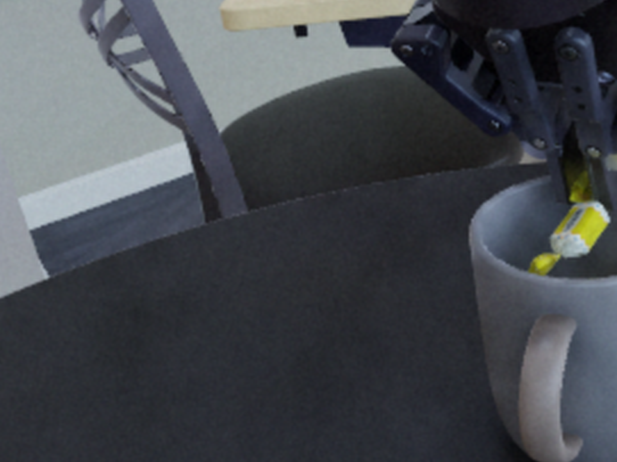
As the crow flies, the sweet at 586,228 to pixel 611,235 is 2.0 in.
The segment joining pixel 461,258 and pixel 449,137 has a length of 32.8 in.
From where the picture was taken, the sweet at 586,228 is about 14.8 in away.
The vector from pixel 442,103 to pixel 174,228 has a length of 39.2 in.
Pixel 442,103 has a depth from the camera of 58.7 in.
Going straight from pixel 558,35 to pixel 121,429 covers 11.7 in.
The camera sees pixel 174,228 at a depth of 90.9 in.
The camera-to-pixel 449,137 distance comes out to 54.3 in.
